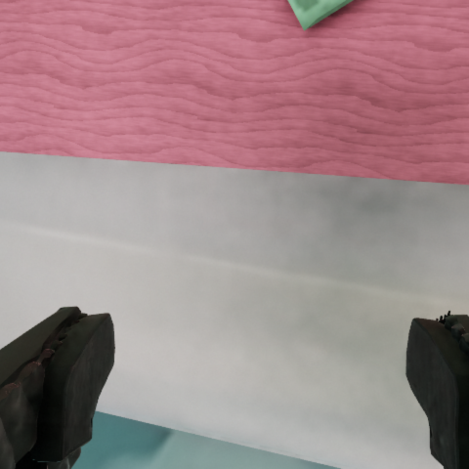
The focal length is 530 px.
Query: How far do the fingertips need to slide left or right to match up with the spot at pixel x=34, y=62?
a) right by 95 millimetres b) left by 95 millimetres
Result: b
Query: You're trying to reach the spot at pixel x=285, y=293. Move left or right?
a) left b) right
Result: b
Query: Along the gripper's pointing direction, would the spot at pixel x=285, y=293 lie beyond a 260 millimetres advance?
a) No b) Yes
Result: a
Query: Please report the left/right offset of the spot at pixel x=260, y=391 from the gripper.
Result: Right by 4 millimetres
